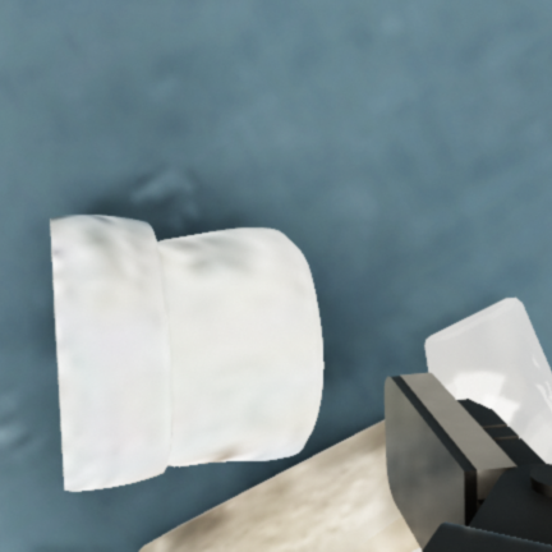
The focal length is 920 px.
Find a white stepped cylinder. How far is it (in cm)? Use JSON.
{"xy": [256, 387], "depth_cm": 16.7}
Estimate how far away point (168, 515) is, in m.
0.228
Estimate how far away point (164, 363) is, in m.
0.163
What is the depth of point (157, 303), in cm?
16.5
